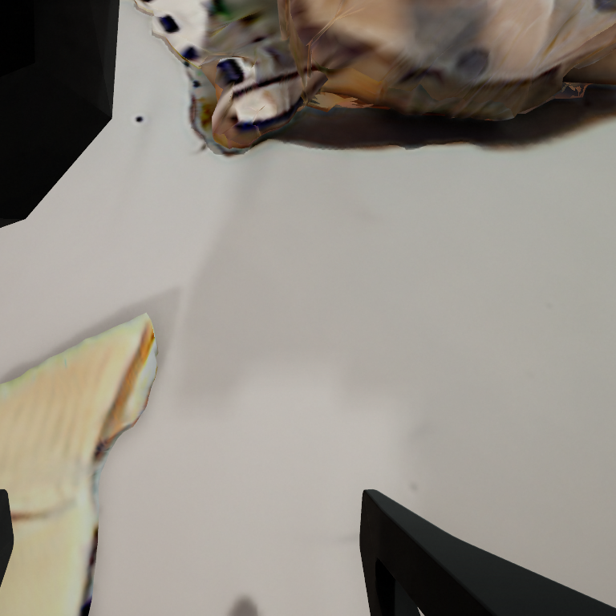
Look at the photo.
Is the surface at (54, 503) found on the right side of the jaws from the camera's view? no
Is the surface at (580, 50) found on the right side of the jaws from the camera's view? yes
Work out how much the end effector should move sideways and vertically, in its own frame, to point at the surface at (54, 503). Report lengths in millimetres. left: 43 millimetres and down: 25 millimetres
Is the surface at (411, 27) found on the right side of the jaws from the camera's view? yes
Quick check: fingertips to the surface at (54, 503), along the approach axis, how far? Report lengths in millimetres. 40 millimetres
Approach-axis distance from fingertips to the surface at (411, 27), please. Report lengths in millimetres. 108 millimetres
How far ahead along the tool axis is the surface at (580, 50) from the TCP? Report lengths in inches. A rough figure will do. 5 inches
